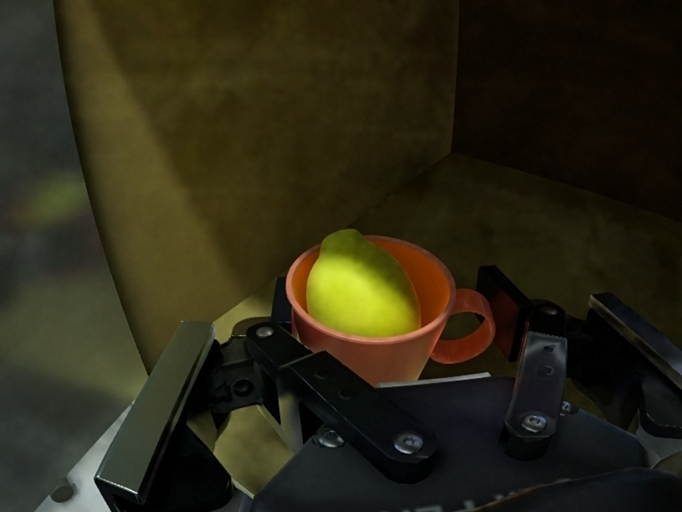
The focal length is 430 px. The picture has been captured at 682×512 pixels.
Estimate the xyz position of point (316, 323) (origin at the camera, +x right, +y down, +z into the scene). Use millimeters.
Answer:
(-7, 20, 127)

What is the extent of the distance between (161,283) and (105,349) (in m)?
0.043

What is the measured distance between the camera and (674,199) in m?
0.314

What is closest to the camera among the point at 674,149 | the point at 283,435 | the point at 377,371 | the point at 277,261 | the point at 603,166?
the point at 283,435

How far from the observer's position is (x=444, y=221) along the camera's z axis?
31.1 cm

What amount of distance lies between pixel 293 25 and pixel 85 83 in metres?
0.114

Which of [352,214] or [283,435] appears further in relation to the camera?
[352,214]

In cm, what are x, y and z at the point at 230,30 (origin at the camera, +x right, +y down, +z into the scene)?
(-4.8, -9.9, 16.5)

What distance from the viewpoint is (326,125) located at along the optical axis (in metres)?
0.247

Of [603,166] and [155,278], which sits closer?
[155,278]

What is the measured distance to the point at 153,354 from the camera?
0.190m

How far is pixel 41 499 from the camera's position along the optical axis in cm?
12.0

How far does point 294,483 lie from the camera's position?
7.0cm

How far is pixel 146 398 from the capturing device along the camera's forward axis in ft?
0.265

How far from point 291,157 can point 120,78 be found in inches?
4.41

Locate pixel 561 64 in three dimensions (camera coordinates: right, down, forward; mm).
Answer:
(203, -171, 326)

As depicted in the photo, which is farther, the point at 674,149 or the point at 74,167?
the point at 674,149

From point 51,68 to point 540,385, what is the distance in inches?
6.15

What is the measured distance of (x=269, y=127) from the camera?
0.208m

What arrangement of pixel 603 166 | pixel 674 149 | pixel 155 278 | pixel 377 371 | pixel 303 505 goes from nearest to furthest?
pixel 303 505 < pixel 377 371 < pixel 155 278 < pixel 674 149 < pixel 603 166

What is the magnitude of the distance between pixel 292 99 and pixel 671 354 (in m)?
0.202

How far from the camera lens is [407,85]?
1.037 feet

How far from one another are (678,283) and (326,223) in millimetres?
259
